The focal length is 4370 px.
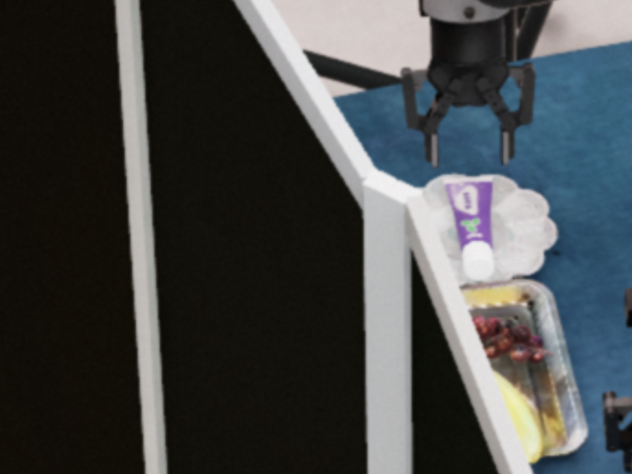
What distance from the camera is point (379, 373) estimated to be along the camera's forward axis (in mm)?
3169

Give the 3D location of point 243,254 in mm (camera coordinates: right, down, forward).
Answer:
(-57, 14, 3446)

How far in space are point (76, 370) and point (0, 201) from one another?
7.10 inches

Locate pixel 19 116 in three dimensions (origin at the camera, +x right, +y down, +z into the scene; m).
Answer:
(-0.271, -0.110, 4.002)

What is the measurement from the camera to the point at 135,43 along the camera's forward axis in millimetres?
3580

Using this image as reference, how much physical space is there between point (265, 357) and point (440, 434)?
1.329ft

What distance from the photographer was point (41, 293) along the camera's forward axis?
13.522ft

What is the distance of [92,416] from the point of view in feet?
13.456

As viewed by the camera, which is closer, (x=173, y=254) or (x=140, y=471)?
(x=173, y=254)

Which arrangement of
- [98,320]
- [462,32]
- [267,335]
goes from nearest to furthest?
1. [267,335]
2. [98,320]
3. [462,32]

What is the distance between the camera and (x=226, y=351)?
358.0 centimetres

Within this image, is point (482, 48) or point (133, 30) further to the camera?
point (482, 48)

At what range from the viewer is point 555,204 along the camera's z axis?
15.034 ft

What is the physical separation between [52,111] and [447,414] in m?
0.948

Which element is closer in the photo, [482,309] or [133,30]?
[133,30]

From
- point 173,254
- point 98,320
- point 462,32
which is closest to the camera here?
point 173,254

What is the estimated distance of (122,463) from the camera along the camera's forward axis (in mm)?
4065

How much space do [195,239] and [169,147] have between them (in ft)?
0.256

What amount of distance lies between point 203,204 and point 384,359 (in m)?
0.414

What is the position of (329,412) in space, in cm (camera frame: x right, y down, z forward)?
(1.0, 13.3, 332.5)

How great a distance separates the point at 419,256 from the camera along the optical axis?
9.919ft

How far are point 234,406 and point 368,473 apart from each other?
37.7 cm

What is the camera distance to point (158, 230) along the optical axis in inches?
145.45
